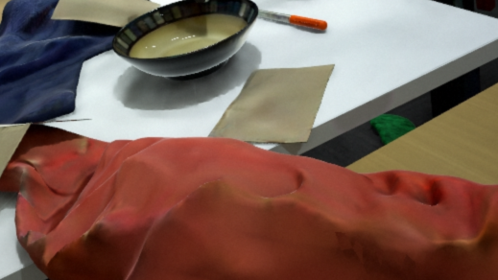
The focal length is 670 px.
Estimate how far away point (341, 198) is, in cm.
47.0
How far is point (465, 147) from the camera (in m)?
0.608
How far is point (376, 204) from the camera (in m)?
0.457
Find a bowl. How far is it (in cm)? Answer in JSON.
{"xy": [174, 38], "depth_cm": 97.0}
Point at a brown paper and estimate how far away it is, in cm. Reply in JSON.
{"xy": [261, 106], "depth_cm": 77.1}
